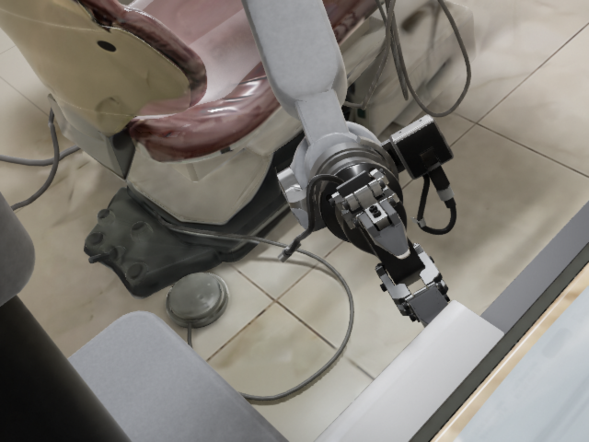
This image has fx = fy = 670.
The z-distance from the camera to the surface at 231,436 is 1.03 m.
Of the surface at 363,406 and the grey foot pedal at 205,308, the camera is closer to the surface at 363,406.
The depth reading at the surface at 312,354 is 1.40 m.
